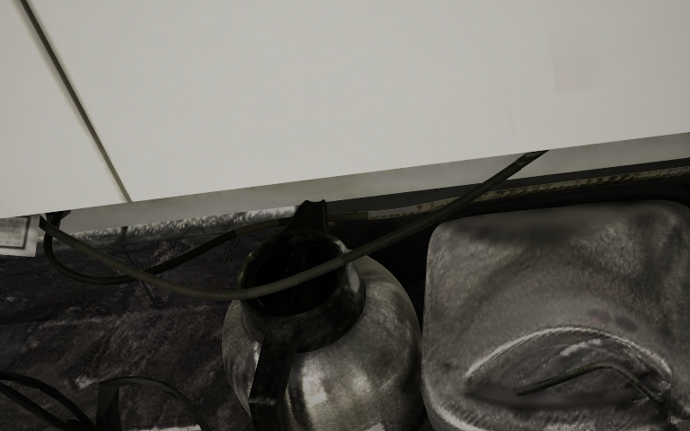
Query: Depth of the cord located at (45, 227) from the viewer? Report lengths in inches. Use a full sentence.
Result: The camera sees the cord located at (45, 227) at a depth of 35.2 in.
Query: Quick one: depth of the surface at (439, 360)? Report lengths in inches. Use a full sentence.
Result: The range from the camera to the surface at (439, 360) is 34.6 in.
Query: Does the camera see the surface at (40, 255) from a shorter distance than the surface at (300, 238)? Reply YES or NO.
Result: NO
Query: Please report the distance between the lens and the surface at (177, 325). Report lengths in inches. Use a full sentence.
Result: Looking through the camera, the surface at (177, 325) is about 42.5 in away.
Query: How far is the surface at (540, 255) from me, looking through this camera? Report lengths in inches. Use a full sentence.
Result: The estimated depth of the surface at (540, 255) from the camera is 35.4 in.
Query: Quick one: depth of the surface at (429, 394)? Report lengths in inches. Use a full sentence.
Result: Seen from the camera, the surface at (429, 394) lies at a depth of 34.4 in.
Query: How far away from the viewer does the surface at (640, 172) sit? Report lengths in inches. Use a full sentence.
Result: From the look of it, the surface at (640, 172) is 37.1 in from the camera.
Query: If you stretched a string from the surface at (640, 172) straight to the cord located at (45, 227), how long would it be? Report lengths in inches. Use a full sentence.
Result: The direct distance between the surface at (640, 172) and the cord located at (45, 227) works out to 19.3 in.
